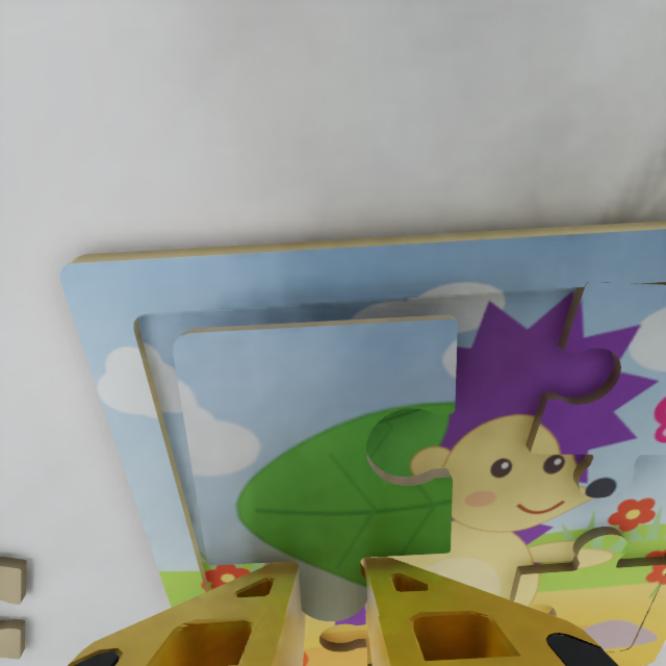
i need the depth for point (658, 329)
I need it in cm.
Roughly 9.1 centimeters.

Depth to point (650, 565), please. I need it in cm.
Roughly 12.7 centimeters.

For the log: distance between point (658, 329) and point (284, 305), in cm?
Roughly 7.5 centimeters.

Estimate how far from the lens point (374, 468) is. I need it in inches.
Roughly 2.9 inches.

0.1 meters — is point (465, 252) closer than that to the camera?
Yes.

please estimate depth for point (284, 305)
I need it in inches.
Roughly 3.4 inches.

